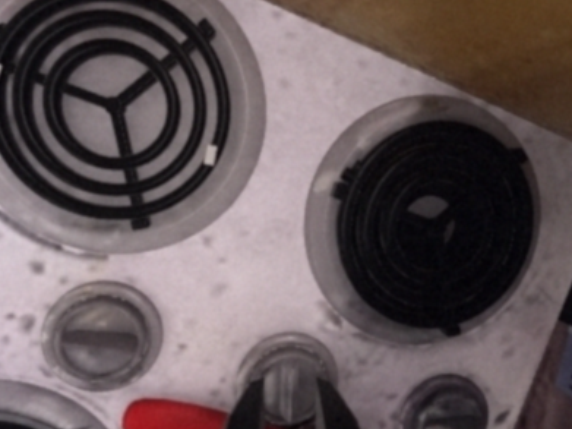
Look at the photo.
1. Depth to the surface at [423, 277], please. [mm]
Approx. 192 mm.
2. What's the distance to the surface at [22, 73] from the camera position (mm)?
Approx. 154 mm.
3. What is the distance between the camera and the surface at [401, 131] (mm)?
Approx. 181 mm.
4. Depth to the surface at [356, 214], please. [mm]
Approx. 195 mm.
